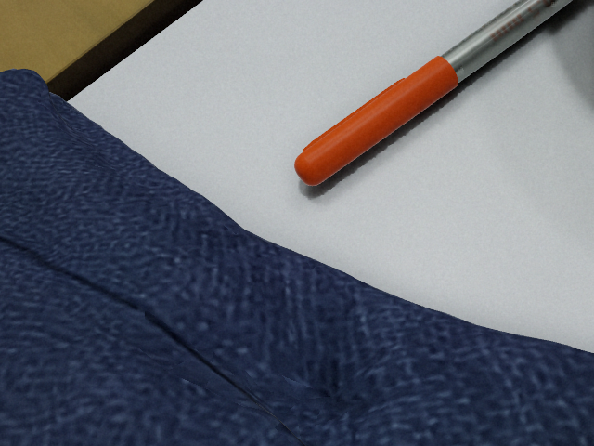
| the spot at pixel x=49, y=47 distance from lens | 32.6 cm. |
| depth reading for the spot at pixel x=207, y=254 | 16.9 cm. |
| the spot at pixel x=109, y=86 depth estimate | 29.0 cm. |
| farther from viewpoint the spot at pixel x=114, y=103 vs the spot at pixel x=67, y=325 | The spot at pixel x=114, y=103. |
